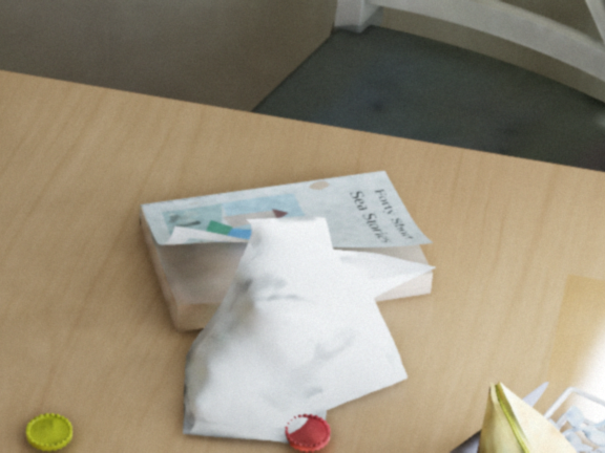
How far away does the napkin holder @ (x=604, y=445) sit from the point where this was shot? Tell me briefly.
Somewhere near 1.56 meters.

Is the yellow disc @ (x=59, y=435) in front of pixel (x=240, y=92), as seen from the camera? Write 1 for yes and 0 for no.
1

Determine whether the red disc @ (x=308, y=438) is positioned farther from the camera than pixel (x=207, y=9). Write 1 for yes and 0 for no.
0

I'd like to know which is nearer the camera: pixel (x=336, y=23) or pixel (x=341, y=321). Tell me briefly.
Pixel (x=341, y=321), I think.

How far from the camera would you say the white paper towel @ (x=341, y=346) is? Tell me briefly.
1.64 meters, roughly.

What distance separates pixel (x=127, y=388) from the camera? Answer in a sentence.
The camera is 1.64 meters from pixel (x=127, y=388).

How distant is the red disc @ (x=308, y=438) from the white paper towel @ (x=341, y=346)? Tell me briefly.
0.08 meters

